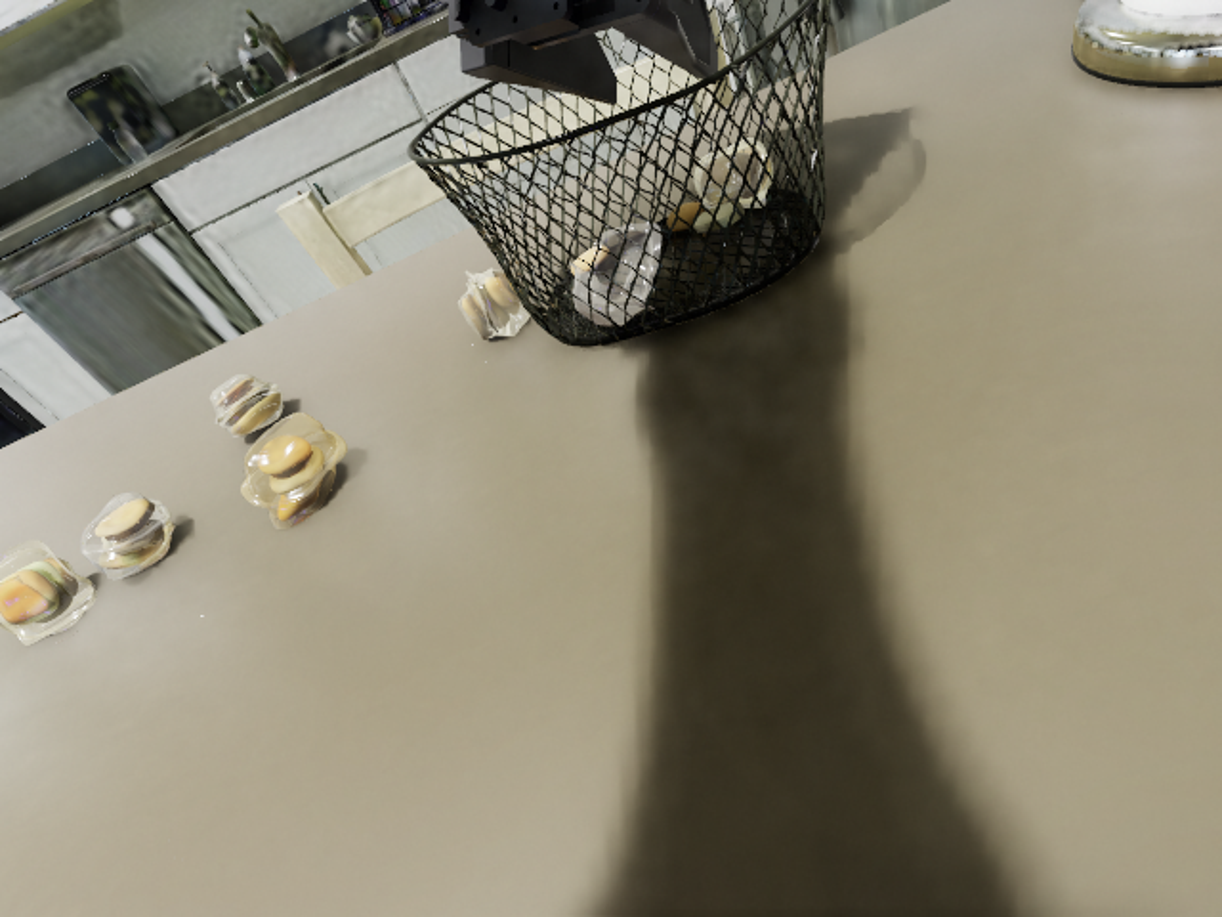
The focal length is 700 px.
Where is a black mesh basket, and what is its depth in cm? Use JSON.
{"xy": [558, 291], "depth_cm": 39.5}
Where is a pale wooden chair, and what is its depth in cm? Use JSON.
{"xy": [317, 228], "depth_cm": 69.0}
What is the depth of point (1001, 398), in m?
0.22
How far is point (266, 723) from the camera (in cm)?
24.0
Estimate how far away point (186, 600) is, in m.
0.32
